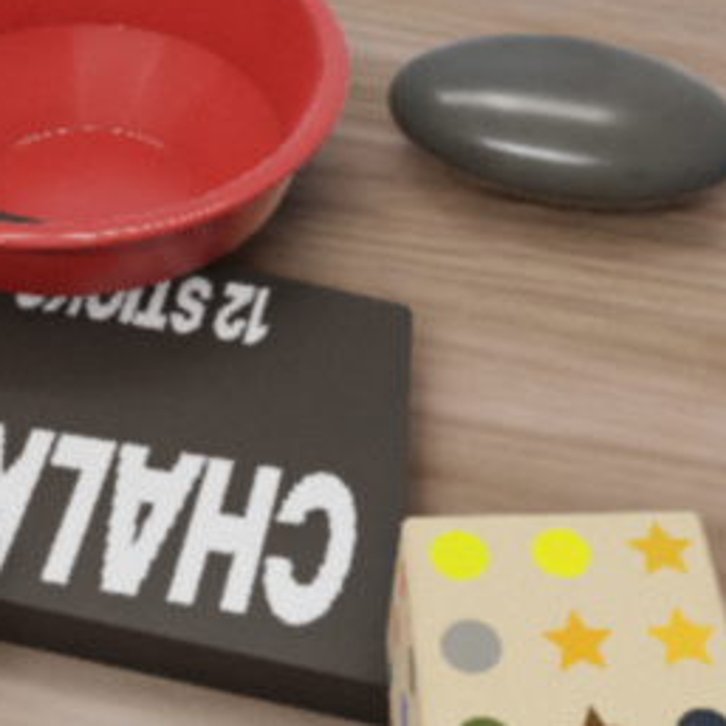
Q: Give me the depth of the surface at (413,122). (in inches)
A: roughly 16.9 inches
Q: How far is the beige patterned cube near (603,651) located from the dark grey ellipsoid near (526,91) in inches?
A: roughly 8.5 inches
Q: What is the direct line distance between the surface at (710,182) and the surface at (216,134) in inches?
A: roughly 6.2 inches
